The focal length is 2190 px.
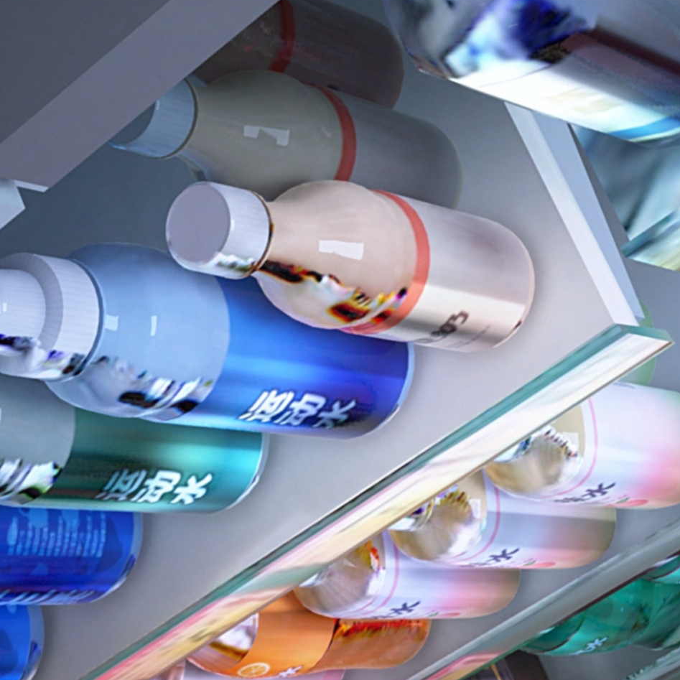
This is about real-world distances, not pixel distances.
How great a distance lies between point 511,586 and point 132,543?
1.051 ft

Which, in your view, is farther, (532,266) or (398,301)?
(532,266)

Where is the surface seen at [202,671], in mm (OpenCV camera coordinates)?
(-74, 179, 1183)

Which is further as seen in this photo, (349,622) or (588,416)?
(349,622)

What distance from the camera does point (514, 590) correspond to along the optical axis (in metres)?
1.231

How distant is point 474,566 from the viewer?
1.138 meters

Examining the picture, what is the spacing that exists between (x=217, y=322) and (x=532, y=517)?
14.65 inches

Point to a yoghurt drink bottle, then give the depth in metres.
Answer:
(478,286), 0.840 metres

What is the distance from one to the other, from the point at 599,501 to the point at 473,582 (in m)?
0.104

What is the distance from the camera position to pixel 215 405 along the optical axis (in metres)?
0.813

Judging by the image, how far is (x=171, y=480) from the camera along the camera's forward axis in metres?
0.897

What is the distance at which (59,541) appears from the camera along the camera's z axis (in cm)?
93.3

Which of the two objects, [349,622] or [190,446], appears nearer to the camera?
[190,446]

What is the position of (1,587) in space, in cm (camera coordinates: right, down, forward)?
(-14.2, 10.4, 92.0)

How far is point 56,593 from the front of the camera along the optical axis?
95.2cm

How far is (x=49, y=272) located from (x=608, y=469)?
0.419 metres

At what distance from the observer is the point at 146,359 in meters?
0.771

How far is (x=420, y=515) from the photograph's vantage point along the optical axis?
3.527 feet
